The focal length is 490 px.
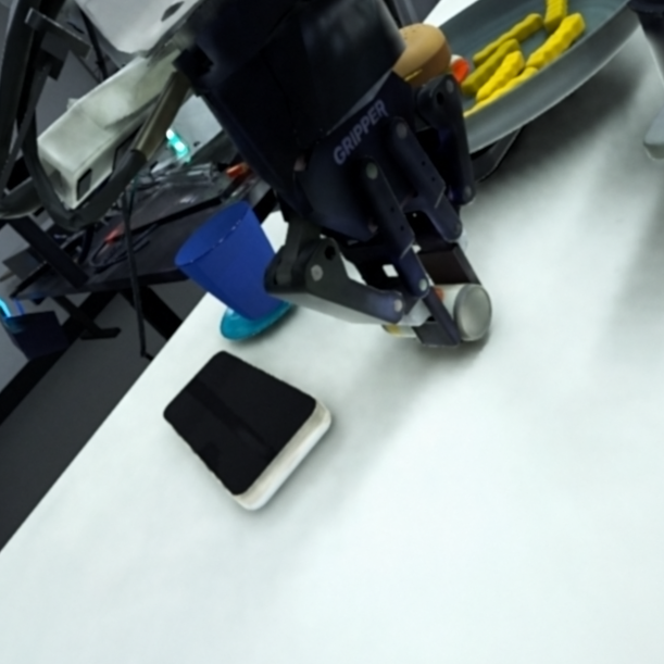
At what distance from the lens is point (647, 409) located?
0.202m

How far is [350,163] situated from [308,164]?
0.83 inches

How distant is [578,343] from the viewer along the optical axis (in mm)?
238

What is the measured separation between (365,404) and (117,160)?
7.07 inches

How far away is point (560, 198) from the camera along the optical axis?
0.319 metres

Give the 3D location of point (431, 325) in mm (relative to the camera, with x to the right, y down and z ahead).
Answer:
(46, -3, 249)

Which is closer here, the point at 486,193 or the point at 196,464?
the point at 196,464

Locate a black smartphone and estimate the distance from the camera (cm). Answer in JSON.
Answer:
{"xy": [220, 427], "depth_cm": 31.1}

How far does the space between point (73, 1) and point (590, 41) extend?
0.678 meters

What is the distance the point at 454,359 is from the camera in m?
0.270

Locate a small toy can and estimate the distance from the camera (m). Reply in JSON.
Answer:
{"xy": [461, 299], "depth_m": 0.247}

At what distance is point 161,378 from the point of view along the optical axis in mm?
451

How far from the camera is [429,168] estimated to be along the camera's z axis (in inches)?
8.65

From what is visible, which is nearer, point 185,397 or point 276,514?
point 276,514

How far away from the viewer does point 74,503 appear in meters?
0.375

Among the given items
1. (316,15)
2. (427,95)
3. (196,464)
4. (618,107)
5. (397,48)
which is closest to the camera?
(316,15)

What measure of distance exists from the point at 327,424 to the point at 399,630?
11.2 centimetres

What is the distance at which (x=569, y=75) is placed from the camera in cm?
30.0

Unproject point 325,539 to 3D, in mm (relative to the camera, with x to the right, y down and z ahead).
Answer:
(-5, 96, 231)

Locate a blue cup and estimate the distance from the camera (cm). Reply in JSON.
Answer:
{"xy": [236, 237], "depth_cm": 36.5}
